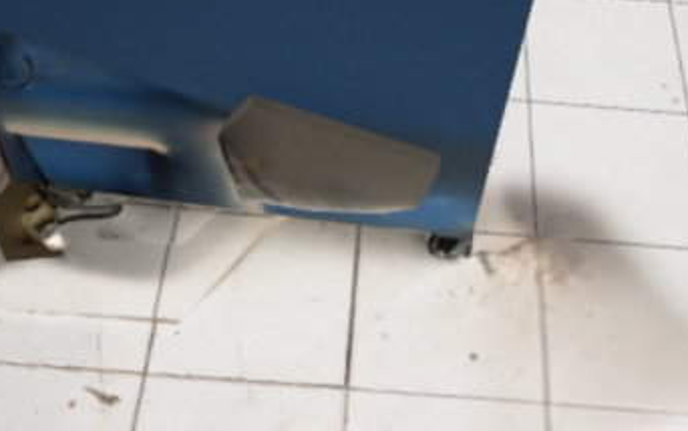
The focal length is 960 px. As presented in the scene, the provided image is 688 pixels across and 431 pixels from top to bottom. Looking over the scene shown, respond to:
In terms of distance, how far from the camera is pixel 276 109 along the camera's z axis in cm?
127.2

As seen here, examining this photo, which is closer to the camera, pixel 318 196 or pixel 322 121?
pixel 322 121

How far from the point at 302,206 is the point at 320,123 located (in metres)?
0.176

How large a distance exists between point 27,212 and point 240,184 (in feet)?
1.280

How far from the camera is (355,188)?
53.23 inches

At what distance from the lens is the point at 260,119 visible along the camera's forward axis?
4.174 feet

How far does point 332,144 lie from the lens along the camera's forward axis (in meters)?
1.292

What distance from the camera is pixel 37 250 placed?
5.023 ft

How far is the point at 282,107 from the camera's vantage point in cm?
127.7

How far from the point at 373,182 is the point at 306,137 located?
11.8cm

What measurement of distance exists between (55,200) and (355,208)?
19.81 inches

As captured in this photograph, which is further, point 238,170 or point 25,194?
point 25,194

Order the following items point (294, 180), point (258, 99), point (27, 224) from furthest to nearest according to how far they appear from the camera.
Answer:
point (27, 224) → point (294, 180) → point (258, 99)

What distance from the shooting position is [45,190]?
5.129 ft

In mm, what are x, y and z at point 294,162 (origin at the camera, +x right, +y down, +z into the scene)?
(-68, -73, 1322)

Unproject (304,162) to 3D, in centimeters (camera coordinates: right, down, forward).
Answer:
(-5.4, -7.3, 131.9)

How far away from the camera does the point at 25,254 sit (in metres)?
1.536
